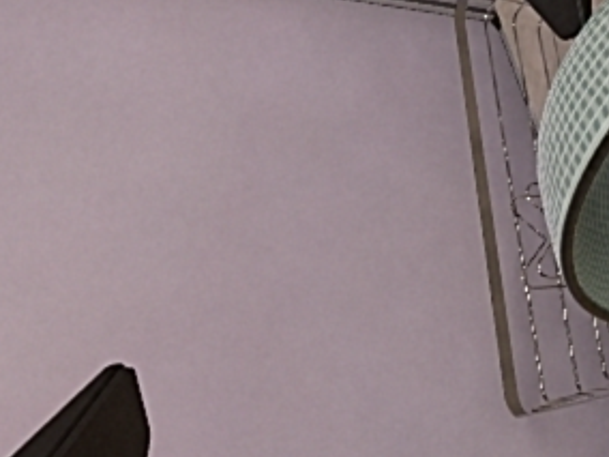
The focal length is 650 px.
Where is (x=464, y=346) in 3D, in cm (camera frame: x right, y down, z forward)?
(14.8, 10.7, 58.1)

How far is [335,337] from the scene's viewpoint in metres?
0.57

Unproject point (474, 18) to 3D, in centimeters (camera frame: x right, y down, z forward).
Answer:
(24.5, -30.1, 88.4)

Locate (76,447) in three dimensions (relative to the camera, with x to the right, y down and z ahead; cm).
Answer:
(-2.1, 2.2, 7.6)

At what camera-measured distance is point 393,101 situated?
2.482 feet

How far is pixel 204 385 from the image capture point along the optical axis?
0.54 m

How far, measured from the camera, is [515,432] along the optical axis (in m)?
0.54

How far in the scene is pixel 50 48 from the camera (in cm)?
72.5

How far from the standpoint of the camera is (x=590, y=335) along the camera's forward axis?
0.60 metres

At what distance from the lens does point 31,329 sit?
553 millimetres

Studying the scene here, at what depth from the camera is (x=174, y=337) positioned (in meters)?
0.56

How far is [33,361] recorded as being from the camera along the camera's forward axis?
1.769 ft
